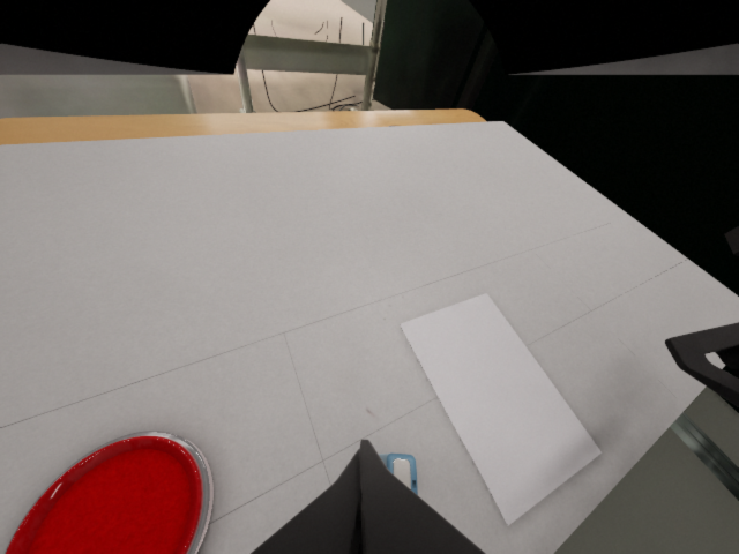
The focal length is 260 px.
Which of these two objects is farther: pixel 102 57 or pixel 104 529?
pixel 104 529

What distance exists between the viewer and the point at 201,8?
0.012 meters

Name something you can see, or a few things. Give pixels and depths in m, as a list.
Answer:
- white paper sheet (461,345): 0.229 m

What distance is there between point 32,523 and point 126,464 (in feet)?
0.115

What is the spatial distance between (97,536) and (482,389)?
0.236m

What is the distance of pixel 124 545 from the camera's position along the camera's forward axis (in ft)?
0.405

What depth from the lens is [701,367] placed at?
0.386 ft

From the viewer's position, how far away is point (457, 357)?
0.222 metres

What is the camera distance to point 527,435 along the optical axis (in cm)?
19.5

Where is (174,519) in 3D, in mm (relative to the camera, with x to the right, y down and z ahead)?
(-97, 121, 131)

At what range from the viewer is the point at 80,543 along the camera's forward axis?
4.78 inches

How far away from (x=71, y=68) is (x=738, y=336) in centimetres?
24.2

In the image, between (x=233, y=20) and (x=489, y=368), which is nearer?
(x=233, y=20)

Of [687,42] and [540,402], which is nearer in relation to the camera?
[687,42]

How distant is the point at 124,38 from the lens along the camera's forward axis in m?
0.013

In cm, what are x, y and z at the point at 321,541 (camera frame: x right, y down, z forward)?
(-0.8, 4.5, 4.4)

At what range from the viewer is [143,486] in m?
0.136

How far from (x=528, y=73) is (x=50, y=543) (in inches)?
9.01
